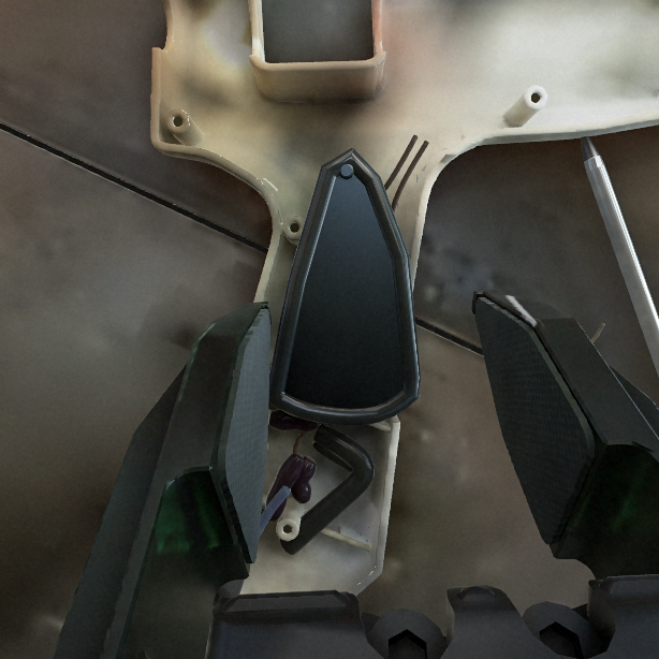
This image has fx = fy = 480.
the black tapered panel at (363, 366) distance to camera = 0.109m
depth to the spot at (193, 16) = 0.125m
sensor-to-spot at (552, 539) distance = 0.073m
the spot at (201, 359) range from camera = 0.075m
